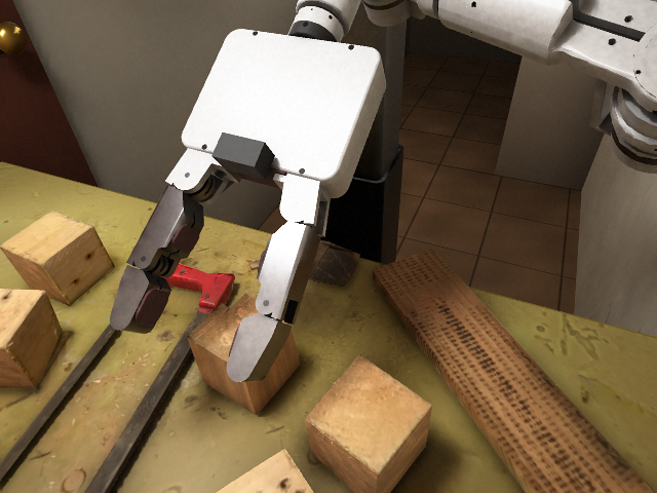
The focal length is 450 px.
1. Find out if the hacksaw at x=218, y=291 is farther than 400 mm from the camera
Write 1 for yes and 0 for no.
1
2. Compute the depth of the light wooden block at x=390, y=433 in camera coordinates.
363 mm
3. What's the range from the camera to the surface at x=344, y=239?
909 mm
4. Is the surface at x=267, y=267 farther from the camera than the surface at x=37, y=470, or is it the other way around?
the surface at x=37, y=470
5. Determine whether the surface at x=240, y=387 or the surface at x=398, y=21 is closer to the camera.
the surface at x=240, y=387
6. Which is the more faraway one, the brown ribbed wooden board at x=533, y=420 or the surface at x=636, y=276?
the surface at x=636, y=276
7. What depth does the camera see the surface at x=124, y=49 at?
1116 mm
